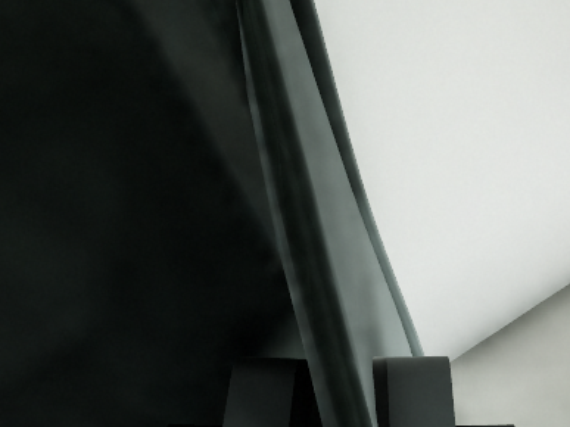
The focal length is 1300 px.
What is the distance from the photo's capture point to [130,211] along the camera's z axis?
0.336 ft

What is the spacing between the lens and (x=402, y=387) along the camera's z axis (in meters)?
0.100

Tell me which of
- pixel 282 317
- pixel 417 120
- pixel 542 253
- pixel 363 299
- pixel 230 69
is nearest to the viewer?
pixel 230 69

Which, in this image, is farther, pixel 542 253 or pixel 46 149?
pixel 542 253

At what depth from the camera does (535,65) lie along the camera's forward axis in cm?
16.2

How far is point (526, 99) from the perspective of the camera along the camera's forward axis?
0.168m

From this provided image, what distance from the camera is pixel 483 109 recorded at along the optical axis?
6.54 inches

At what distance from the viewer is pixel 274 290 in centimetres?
12.6

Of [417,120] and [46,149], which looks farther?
[417,120]

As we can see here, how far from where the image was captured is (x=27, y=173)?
9.2cm

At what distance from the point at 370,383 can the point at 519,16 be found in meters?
0.068

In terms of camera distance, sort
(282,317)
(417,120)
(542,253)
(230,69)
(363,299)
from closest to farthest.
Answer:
(230,69)
(363,299)
(282,317)
(417,120)
(542,253)

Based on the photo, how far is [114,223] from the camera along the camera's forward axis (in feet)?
0.338

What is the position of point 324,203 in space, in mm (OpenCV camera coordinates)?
(3, -1, 85)

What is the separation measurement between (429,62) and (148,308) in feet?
0.168

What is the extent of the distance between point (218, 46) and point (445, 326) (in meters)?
0.153

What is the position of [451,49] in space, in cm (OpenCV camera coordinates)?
(1.9, -1.9, 15.1)

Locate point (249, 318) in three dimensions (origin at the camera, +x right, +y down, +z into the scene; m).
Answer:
(-0.003, 0.010, 0.130)

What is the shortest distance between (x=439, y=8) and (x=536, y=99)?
0.032 m

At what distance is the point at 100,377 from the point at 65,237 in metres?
0.029

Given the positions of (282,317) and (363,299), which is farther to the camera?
(282,317)

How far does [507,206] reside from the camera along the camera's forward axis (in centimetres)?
19.3

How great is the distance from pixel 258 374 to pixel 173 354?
0.095 ft
